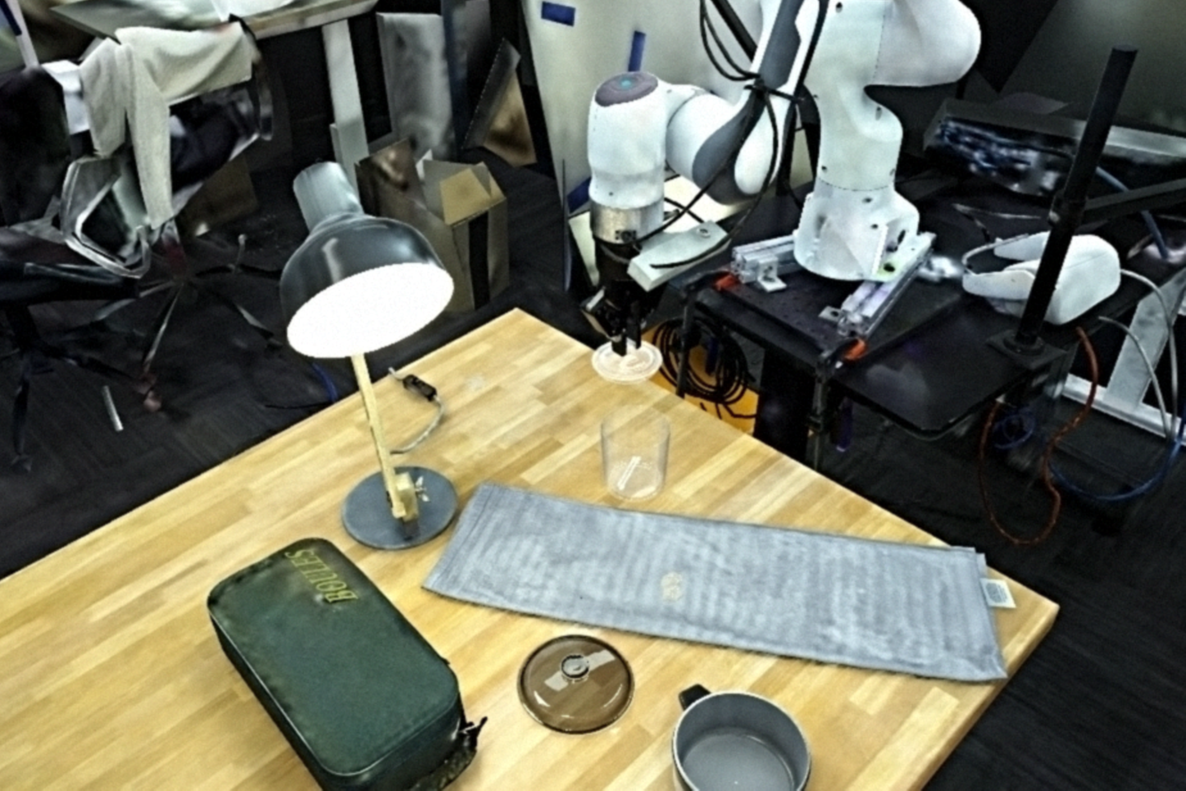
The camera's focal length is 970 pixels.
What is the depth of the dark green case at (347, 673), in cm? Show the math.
Real span ≈ 16.4 cm
Edges: (275, 725), (413, 627)
Span in the image = sqrt((413 - 275)^2 + (725 - 627)^2) = 169 px
Depth = focal length * real span / span in the image = 970 * 16.4 / 169 = 94.1 cm
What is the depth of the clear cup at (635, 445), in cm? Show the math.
Real span ≈ 12.4 cm
Edges: (635, 405), (635, 502)
Span in the image = 502 - 405 = 97 px
Depth = focal length * real span / span in the image = 970 * 12.4 / 97 = 124.0 cm
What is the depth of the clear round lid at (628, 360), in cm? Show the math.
Real span ≈ 9.3 cm
Edges: (593, 369), (660, 353)
Span in the image = sqrt((660 - 593)^2 + (369 - 353)^2) = 69 px
Depth = focal length * real span / span in the image = 970 * 9.3 / 69 = 130.7 cm
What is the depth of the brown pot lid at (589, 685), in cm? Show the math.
Real span ≈ 12.5 cm
Edges: (516, 685), (635, 685)
Span in the image = 635 - 516 = 119 px
Depth = focal length * real span / span in the image = 970 * 12.5 / 119 = 101.9 cm
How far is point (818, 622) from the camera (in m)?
1.072
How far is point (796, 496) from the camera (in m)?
1.242
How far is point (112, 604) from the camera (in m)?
1.151
